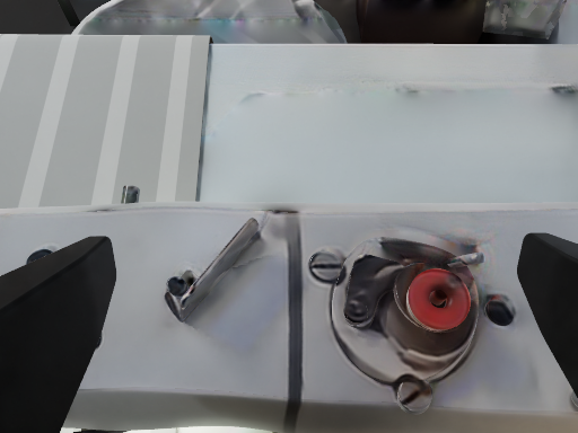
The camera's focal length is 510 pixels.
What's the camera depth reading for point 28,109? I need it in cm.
48.0 cm
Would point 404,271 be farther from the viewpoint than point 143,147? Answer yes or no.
no
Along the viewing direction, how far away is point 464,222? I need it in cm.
20.1 cm
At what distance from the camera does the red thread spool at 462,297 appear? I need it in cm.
16.9 cm
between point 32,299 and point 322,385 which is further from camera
point 322,385
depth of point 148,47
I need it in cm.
51.6 cm
